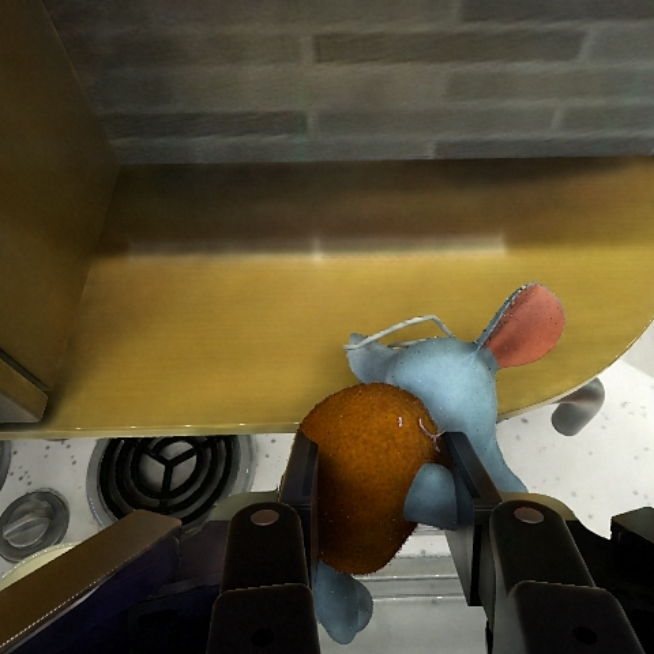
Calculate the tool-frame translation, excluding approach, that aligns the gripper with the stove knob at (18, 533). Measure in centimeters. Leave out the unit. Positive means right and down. [-25.5, 16.0]
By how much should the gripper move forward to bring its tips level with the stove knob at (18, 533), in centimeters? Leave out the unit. 22.2
